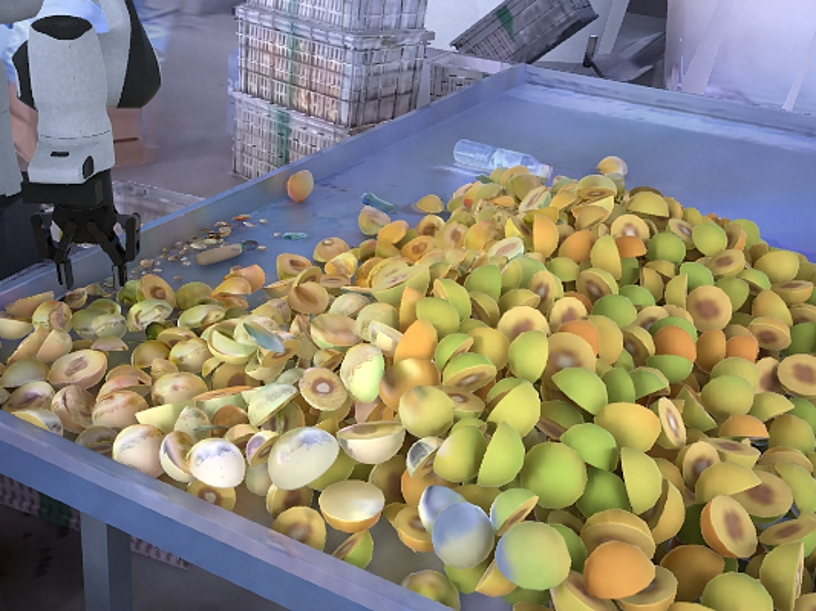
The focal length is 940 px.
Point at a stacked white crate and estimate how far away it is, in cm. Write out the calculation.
Position in the image: (290, 69)
Endpoints: (239, 60), (419, 82)
Size in the image = sqrt((419 - 239)**2 + (82 - 60)**2) = 181 px
Physical size ~ 56.2 cm
Depth = focal length * physical size / size in the image = 940 * 56.2 / 181 = 291.9 cm
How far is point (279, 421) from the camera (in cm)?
97.4
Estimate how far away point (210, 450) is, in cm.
87.6
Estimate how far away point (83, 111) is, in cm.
112.8
